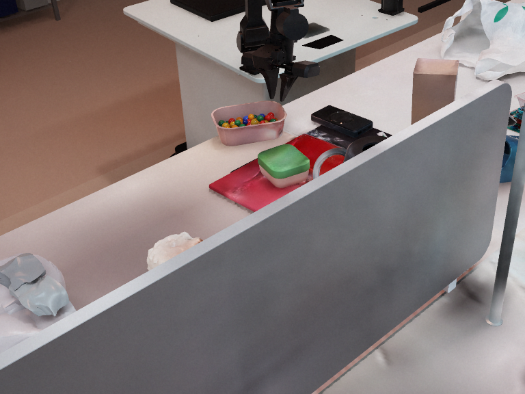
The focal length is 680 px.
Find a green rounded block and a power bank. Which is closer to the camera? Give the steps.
Green rounded block: pixel (286, 173), depth ≈ 135.5 cm
Power bank: pixel (344, 117), depth ≈ 160.3 cm
Comparison: 135.5 < 160.3
Answer: green rounded block
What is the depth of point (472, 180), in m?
1.015
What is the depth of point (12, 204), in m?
2.801
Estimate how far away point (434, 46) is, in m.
1.998
